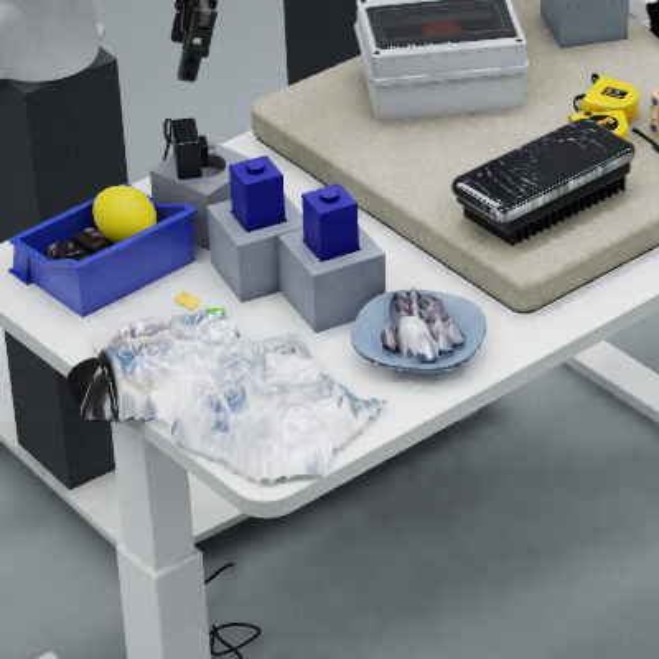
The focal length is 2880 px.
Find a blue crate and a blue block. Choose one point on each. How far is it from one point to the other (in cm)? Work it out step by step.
Blue crate: at (111, 264), depth ≈ 328.5 cm
Blue block: at (325, 216), depth ≈ 321.4 cm
Offset across the image ≈ 25.5 cm
Depth offset = 328.5 - 321.4 = 7.1 cm
Distance = √(offset across the image² + depth offset²) = √(25.5² + 7.1²) = 26.5 cm
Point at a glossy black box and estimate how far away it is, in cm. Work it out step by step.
Location: (544, 165)
Opposite edges: (471, 219), (627, 140)
Size in pixels = √((627 - 471)² + (219 - 140)²) = 175 px
Actual size ≈ 21.0 cm
Depth = focal length · actual size / size in pixels = 2880 · 21.0 / 175 = 345.6 cm
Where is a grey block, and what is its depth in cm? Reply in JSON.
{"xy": [257, 264], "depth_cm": 329.6}
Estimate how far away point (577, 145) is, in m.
3.393
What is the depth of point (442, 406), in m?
3.162
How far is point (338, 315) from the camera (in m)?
3.271
